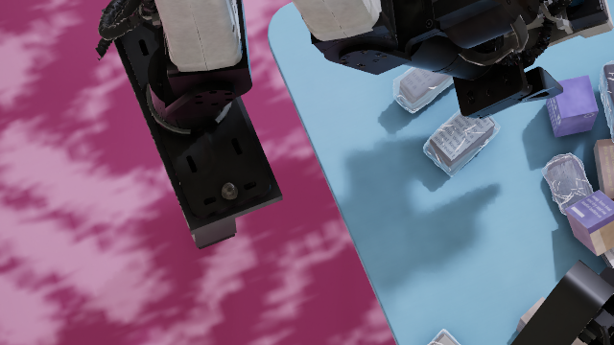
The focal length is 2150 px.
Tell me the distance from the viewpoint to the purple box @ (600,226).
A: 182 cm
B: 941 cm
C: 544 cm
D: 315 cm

A

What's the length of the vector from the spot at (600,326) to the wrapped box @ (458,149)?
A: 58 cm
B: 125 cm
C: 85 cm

A

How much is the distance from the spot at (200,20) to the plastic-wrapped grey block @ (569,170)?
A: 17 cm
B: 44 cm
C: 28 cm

B

